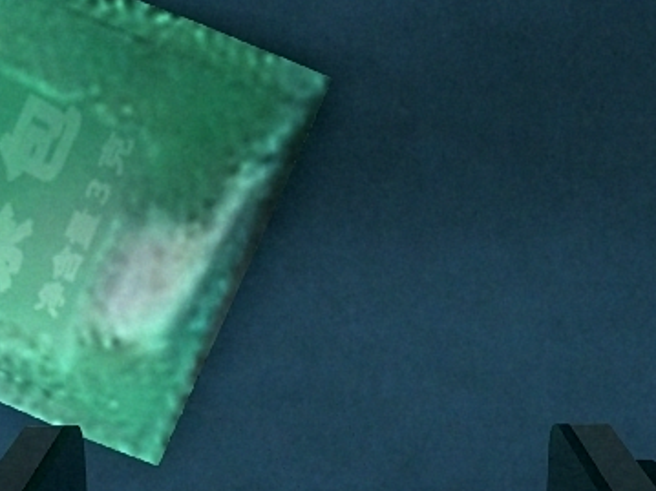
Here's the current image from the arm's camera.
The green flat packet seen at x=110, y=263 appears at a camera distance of 244 millimeters.
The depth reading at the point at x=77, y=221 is 242 millimeters.
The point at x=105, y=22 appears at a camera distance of 242 millimeters.
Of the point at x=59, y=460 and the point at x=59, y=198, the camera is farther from the point at x=59, y=198.
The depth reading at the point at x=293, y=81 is 244 millimeters.
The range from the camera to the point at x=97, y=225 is 242 millimeters.
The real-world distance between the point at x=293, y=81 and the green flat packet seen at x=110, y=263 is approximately 55 millimeters.
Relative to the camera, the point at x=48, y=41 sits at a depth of 240 millimeters.
